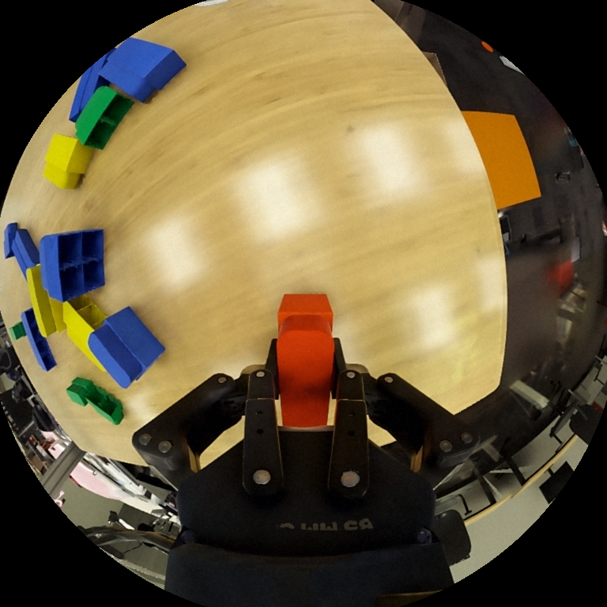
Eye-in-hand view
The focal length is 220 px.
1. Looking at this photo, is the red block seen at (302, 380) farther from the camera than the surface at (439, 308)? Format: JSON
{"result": false}
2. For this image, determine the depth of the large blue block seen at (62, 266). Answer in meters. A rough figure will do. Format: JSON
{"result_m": 0.11}
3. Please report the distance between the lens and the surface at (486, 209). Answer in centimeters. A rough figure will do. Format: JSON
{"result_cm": 14}
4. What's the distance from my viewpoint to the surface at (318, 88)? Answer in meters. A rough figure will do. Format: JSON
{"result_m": 0.12}
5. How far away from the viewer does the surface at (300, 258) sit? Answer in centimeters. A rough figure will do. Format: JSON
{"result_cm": 17}
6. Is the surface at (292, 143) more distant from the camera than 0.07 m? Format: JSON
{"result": true}
